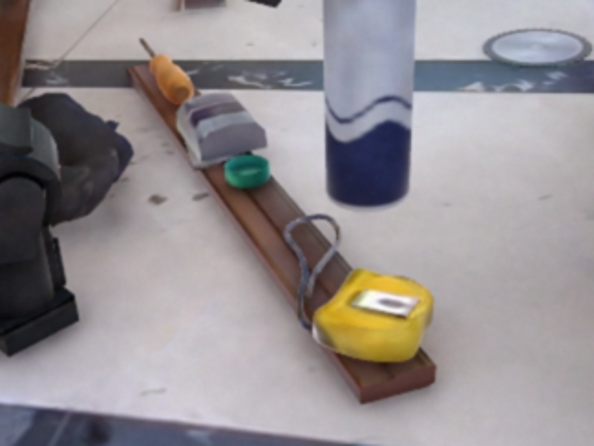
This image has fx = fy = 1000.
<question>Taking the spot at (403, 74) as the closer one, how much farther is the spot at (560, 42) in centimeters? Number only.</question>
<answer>47.2</answer>
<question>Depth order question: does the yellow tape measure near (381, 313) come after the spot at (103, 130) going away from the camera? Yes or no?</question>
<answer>no</answer>
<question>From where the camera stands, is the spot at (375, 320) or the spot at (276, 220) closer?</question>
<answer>spot at (375, 320)</answer>
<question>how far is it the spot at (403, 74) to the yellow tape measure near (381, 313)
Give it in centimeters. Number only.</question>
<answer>15.2</answer>
